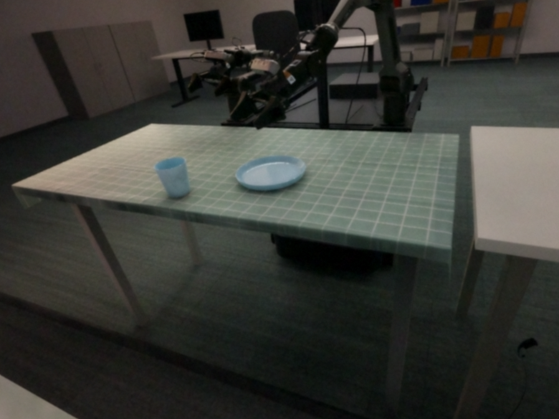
Operator: distance camera the blue plate at (261, 178)
Robot: 85 centimetres
Operator: From the camera's point of view, is the blue cup at (177, 178) or point (182, 249) farther away?
Robot: point (182, 249)
Operator: Checking: how far is point (181, 230) from my camera right now?
Robot: 209 centimetres
